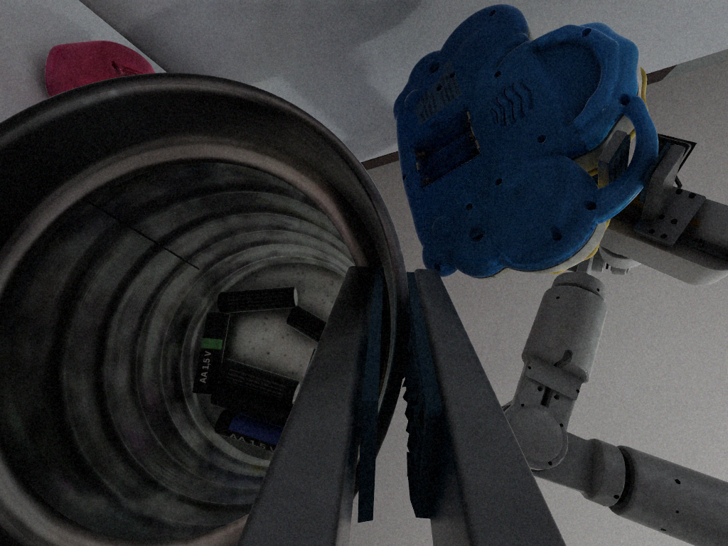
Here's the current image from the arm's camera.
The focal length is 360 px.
In the photo, the battery at pixel (254, 432) is found to the left of the gripper.
In the tool frame, the up-or-down offset from the tool line to the blue toy at pixel (494, 129) is 5cm up.
To bring the tool in line with the blue toy at pixel (494, 129), nudge it right.
